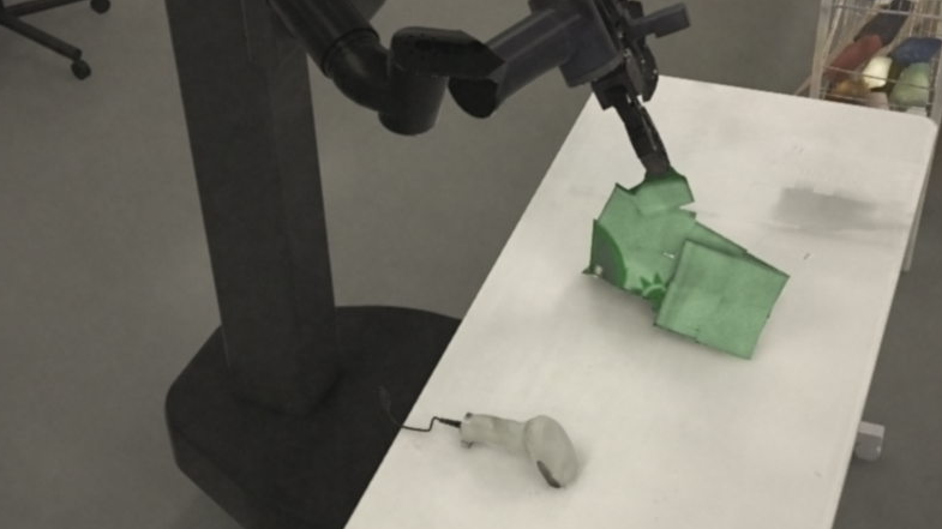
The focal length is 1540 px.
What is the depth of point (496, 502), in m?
2.055
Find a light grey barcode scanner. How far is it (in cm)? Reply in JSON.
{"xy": [546, 440], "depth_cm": 203.8}
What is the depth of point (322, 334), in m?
2.791
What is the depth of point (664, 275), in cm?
225.5
